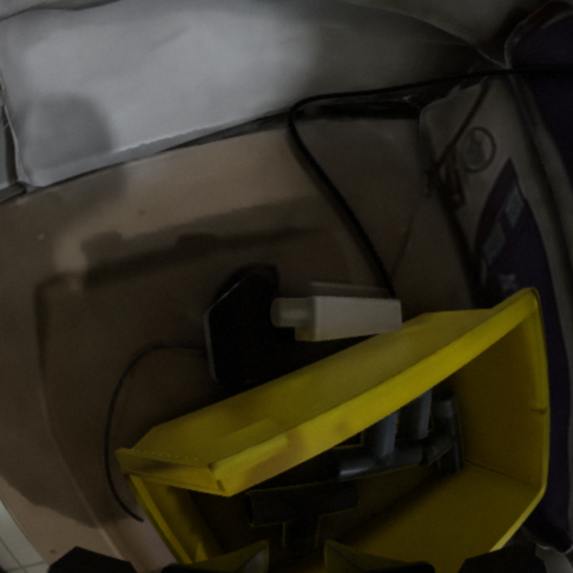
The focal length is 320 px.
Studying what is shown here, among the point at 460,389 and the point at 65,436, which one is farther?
the point at 460,389

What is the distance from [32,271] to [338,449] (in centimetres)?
19.6

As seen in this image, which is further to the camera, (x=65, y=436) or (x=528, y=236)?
(x=528, y=236)

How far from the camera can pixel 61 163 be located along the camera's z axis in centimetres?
15.7

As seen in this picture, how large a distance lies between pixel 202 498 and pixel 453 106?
31.8cm

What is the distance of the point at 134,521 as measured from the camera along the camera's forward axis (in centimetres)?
13.0

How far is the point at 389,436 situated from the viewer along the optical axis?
6.59 inches

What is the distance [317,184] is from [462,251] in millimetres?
140

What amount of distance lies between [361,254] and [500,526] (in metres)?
0.20

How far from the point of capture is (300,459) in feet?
0.26

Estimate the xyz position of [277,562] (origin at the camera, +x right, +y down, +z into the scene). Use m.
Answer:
(-0.007, 0.177, 0.151)

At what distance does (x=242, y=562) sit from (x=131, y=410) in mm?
92

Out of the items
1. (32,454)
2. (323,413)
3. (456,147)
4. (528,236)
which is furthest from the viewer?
(456,147)

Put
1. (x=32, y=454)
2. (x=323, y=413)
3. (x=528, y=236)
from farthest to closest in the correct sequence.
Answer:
(x=528, y=236) → (x=32, y=454) → (x=323, y=413)

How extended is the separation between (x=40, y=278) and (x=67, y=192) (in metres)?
0.05

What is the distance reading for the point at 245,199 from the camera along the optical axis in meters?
0.18

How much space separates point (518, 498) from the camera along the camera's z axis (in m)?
0.14

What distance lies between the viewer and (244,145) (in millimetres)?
183

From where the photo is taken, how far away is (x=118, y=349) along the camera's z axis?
144 millimetres

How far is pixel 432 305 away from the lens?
220 millimetres

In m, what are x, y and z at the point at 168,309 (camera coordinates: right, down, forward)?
(-0.061, 0.011, 0.156)

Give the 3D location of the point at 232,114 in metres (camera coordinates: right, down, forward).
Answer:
(-0.039, -0.127, 0.211)
